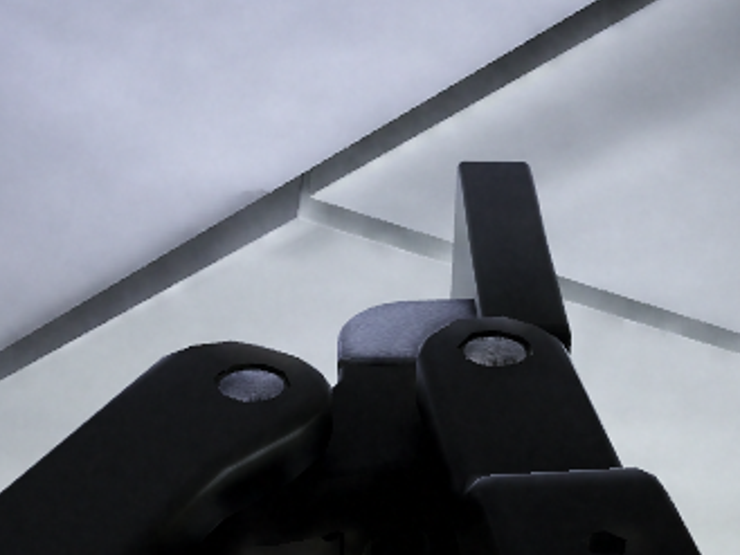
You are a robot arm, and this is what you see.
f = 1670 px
Operator: What depth does the camera see the point at [232, 246] at? Measure in inches.
Robot: 12.0 inches
Operator: I'd like the distance from the camera to the point at [37, 320]. Measure in inches.
Robot: 14.7 inches
Operator: In terms of distance from the camera, does the point at [621, 450] exceed the point at [46, 73]? True or false?
Robot: true
Operator: Compared with the point at [666, 347], is the point at [372, 389] farther from the camera? True or false?
Robot: false
